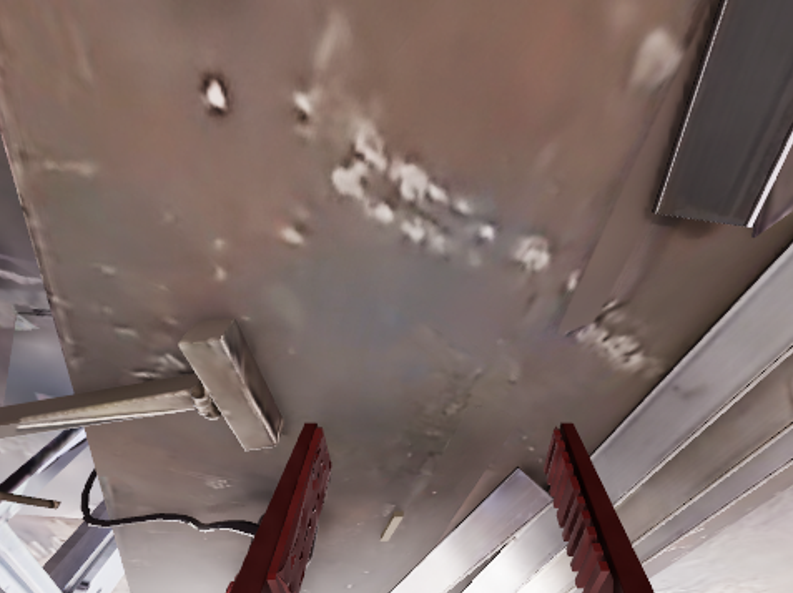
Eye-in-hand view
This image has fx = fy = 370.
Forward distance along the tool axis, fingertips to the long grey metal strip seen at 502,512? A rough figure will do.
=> 0.11 m.
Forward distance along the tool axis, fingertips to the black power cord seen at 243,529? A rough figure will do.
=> 0.07 m.
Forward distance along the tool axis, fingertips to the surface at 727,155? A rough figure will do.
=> 0.10 m.
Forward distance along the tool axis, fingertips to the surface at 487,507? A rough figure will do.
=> 0.12 m.
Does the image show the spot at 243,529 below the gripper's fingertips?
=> Yes.
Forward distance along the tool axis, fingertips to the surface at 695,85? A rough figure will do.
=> 0.11 m.
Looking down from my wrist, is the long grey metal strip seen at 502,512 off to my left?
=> No.
